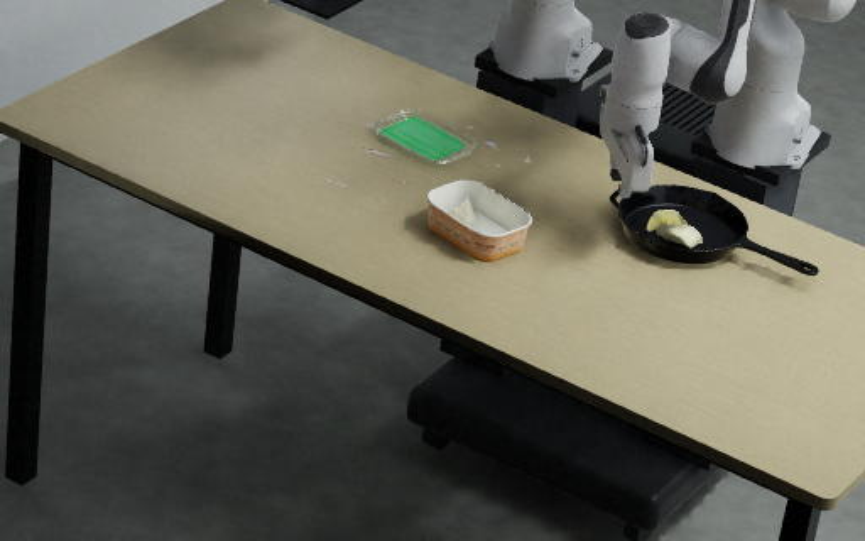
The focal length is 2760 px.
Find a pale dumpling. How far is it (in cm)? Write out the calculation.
Location: (691, 235)
Opposite edges: (660, 226), (702, 241)
Size in pixels = √((702 − 660)² + (241 − 226)²) = 45 px
Actual size ≈ 7.3 cm
Distance from the camera = focal length × actual size ÷ size in pixels = 2760 × 7.3 ÷ 45 = 447.7 cm
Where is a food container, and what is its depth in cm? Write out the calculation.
Location: (487, 239)
Opposite edges: (431, 189), (521, 249)
Size in pixels = √((521 − 431)² + (249 − 189)²) = 108 px
Actual size ≈ 17.8 cm
Distance from the camera = focal length × actual size ÷ size in pixels = 2760 × 17.8 ÷ 108 = 454.9 cm
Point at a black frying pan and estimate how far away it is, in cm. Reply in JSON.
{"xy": [720, 235], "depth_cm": 452.3}
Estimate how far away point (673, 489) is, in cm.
496.6
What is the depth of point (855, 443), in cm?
404.7
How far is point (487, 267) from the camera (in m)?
4.357
